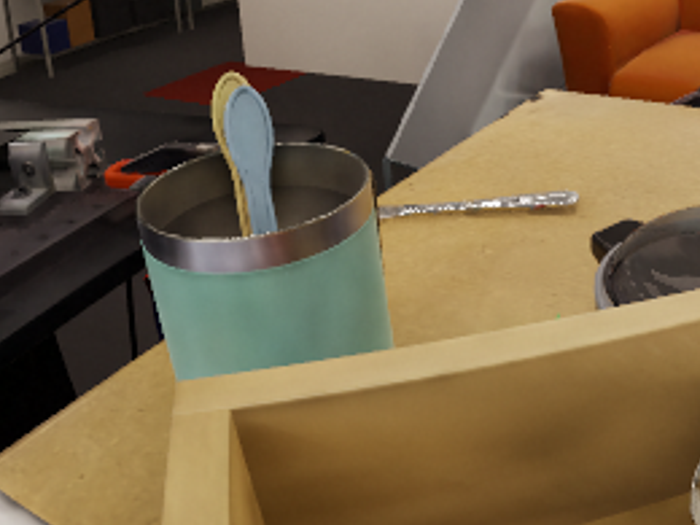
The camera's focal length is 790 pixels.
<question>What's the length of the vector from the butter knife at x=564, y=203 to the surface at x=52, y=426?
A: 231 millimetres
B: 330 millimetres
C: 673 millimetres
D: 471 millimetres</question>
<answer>B: 330 millimetres</answer>
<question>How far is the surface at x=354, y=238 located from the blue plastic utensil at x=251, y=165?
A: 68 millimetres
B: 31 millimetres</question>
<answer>A: 68 millimetres</answer>
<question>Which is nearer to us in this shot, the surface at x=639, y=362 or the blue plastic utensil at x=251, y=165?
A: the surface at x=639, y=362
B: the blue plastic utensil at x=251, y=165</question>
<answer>A: the surface at x=639, y=362</answer>
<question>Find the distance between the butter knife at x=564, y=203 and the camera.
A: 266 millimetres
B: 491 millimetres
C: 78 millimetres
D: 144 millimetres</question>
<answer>B: 491 millimetres</answer>
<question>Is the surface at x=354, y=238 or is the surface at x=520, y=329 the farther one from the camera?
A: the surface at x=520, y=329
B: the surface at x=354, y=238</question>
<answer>B: the surface at x=354, y=238</answer>
